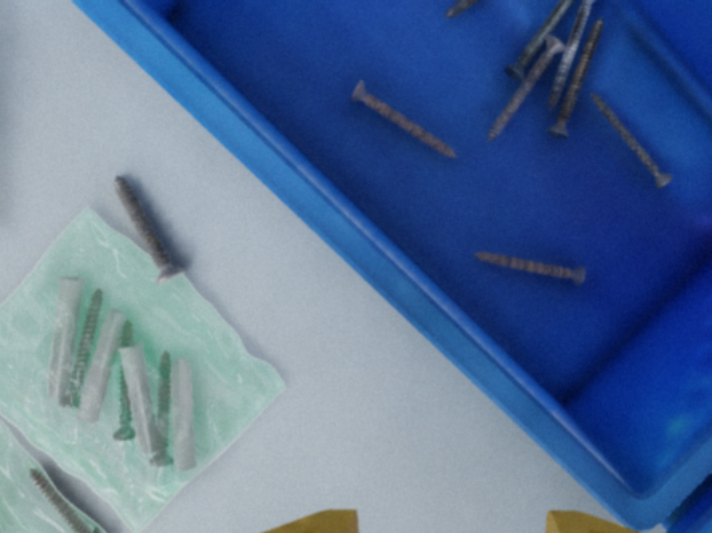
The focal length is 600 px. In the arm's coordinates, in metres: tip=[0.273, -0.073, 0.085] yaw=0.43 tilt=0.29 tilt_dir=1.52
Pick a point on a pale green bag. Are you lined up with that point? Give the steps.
Pale green bag: pixel (127, 349)
Going straight down, the gripper lands at: (410, 374)
Gap right in the picture ≈ -0.070 m
Gap up in the picture ≈ 0.012 m
Picture right, in the arm's axes = (cos(yaw), sin(yaw)) = (cos(0.43), sin(0.43)) = (0.909, 0.417)
Picture up, in the arm's axes = (-sin(yaw), cos(yaw)) = (-0.417, 0.909)
Move = gap right · picture right + gap up · picture up = -0.070 · (0.909, 0.417) + 0.012 · (-0.417, 0.909) = (-0.069, -0.018) m
Target = tip + move = (0.273, -0.073) + (-0.069, -0.018) = (0.204, -0.091) m
Distance to move = √((-0.069)² + (-0.018)²) = 0.071 m
Lined up (within 0.02 m)? 0.071 ≥ 0.02, so no
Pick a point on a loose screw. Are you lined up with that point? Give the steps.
Loose screw: pixel (160, 263)
Going straight down, the gripper lands at: (410, 374)
Gap right in the picture ≈ -0.062 m
Gap up in the picture ≈ 0.033 m
Picture right, in the arm's axes = (cos(yaw), sin(yaw)) = (cos(0.43), sin(0.43)) = (0.909, 0.417)
Picture up, in the arm's axes = (-sin(yaw), cos(yaw)) = (-0.417, 0.909)
Move = gap right · picture right + gap up · picture up = -0.062 · (0.909, 0.417) + 0.033 · (-0.417, 0.909) = (-0.070, 0.004) m
Target = tip + move = (0.273, -0.073) + (-0.070, 0.004) = (0.203, -0.069) m
Distance to move = √((-0.070)² + 0.004²) = 0.070 m
Lined up (within 0.02 m)? 0.070 ≥ 0.02, so no
